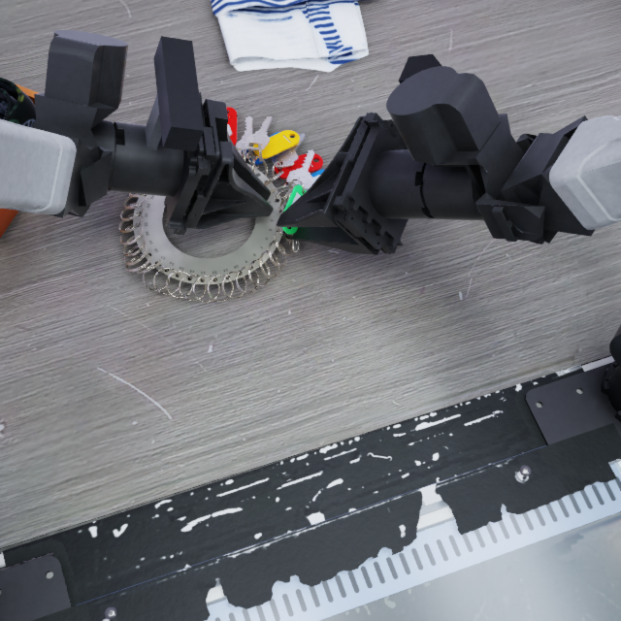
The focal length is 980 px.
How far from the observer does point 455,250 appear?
0.926 m

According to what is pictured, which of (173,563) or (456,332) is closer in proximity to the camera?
(173,563)

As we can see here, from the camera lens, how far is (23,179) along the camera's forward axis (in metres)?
0.629

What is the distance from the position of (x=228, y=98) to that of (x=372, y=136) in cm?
23.7

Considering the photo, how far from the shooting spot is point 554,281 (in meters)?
0.917

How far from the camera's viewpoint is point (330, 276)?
0.905m

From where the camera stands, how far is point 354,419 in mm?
840

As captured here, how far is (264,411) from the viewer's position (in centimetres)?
83.9

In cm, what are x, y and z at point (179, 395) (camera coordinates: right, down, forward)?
(-11.2, 7.3, 84.1)

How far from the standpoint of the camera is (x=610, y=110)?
40.06 inches

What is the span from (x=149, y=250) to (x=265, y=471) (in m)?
0.232

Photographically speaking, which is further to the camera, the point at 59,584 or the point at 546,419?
the point at 546,419

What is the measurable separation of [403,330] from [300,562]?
0.756ft

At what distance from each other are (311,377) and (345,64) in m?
0.361

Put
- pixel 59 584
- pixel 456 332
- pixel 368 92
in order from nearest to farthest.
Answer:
1. pixel 59 584
2. pixel 456 332
3. pixel 368 92

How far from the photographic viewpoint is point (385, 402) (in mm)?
850

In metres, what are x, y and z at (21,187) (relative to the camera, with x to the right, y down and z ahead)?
(-0.186, -0.079, 0.629)
